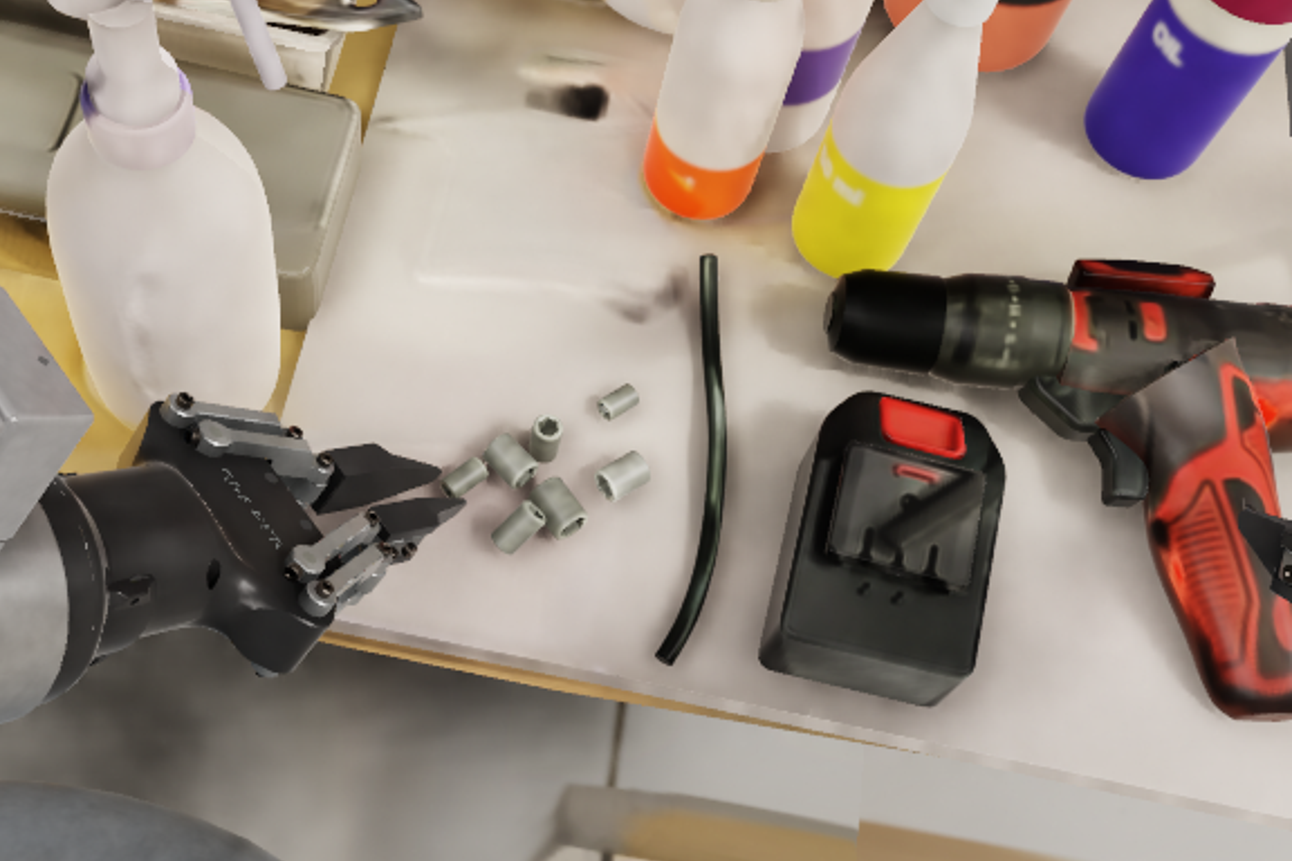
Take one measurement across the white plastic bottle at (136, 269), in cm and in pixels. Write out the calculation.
Real span ≈ 7.0 cm
Endpoints: (60, 282), (273, 248)
Apparent span = √((273 - 60)² + (282 - 248)²) = 216 px
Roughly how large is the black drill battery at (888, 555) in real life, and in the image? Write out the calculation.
Real span ≈ 11.3 cm
Endpoints: (859, 692), (922, 401)
Apparent span = √((922 - 859)² + (692 - 401)²) = 298 px
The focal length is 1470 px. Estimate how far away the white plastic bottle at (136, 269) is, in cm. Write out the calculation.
Depth = focal length × real span / apparent span = 1470 × 7.0 / 216 = 47.6 cm
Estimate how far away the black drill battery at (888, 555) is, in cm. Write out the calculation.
Depth = focal length × real span / apparent span = 1470 × 11.3 / 298 = 55.7 cm
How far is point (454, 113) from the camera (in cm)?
63.4
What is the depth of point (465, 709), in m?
0.838
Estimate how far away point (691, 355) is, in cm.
59.8
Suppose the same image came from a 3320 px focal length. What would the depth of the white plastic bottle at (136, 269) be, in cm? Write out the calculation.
Depth = focal length × real span / apparent span = 3320 × 7.0 / 216 = 107.6 cm
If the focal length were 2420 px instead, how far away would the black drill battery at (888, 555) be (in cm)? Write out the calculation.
Depth = focal length × real span / apparent span = 2420 × 11.3 / 298 = 91.8 cm
